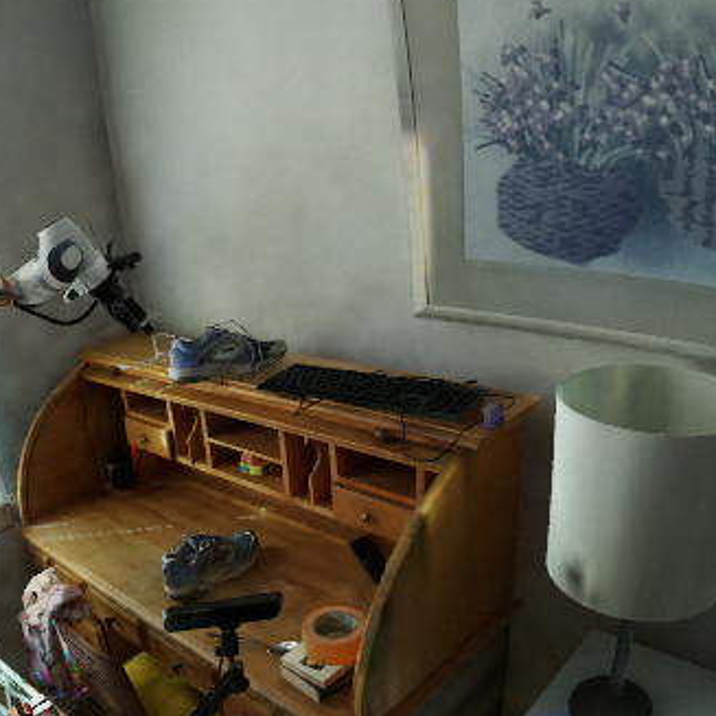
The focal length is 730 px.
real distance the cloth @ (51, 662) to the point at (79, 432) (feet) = 2.5
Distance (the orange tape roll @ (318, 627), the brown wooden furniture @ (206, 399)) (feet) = 1.9
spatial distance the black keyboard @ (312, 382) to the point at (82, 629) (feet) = 3.2
